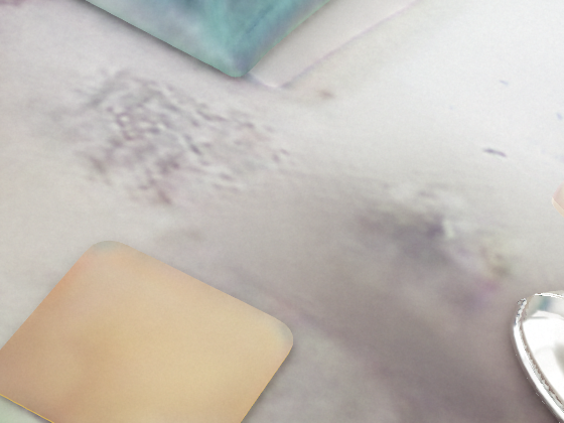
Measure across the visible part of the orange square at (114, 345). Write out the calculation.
Real size: about 15.4 cm
Endpoints: (37, 307), (247, 412)
Size in pixels = sqrt((247 - 37)^2 + (412 - 307)^2) = 235 px
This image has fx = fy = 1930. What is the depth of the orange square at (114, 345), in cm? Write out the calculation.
Distance = focal length * real size / size in pixels = 1930 * 15.4 / 235 = 126.5 cm
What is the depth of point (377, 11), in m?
1.54
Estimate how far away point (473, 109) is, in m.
1.46
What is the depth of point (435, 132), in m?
1.43
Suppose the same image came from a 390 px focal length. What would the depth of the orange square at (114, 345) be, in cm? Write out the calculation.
Distance = focal length * real size / size in pixels = 390 * 15.4 / 235 = 25.6 cm
